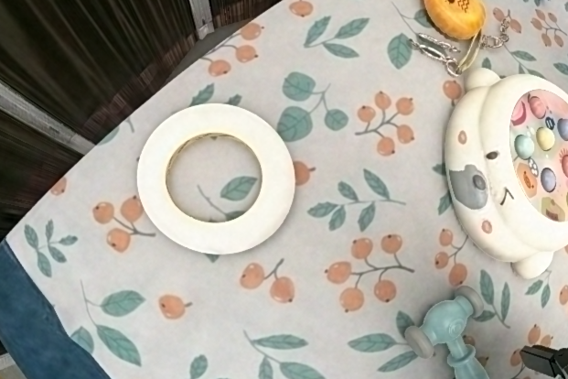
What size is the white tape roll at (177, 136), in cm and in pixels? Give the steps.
Real span ≈ 13.5 cm
Edge pixels: (161, 123), (271, 234)
Apparent span = √((271 − 161)² + (234 − 123)²) = 156 px
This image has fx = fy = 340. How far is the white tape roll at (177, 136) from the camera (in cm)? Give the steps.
Depth = focal length × real span ÷ apparent span = 340 × 13.5 ÷ 156 = 29.4 cm
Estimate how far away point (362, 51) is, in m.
0.330
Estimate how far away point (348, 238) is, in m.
0.290
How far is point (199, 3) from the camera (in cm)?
95.4
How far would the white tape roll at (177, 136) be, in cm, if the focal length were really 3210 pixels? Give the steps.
Depth = focal length × real span ÷ apparent span = 3210 × 13.5 ÷ 156 = 277.8 cm
